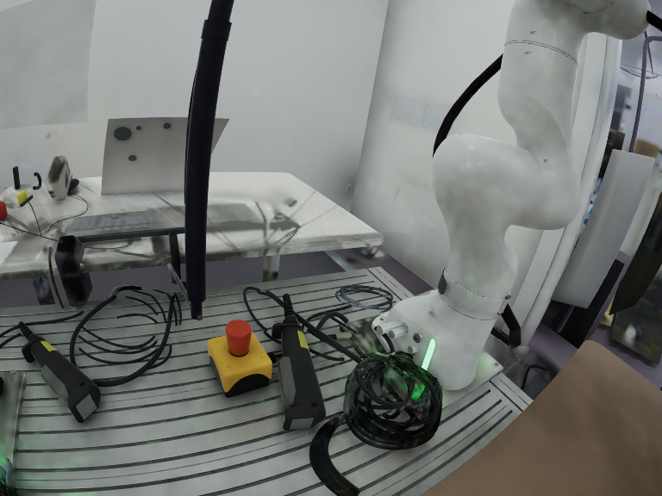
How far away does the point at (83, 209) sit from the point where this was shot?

68.3 cm

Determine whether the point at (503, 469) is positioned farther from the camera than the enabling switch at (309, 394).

no

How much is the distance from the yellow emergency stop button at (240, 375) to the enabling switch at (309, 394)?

9.8 cm

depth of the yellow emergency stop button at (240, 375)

40.2 cm

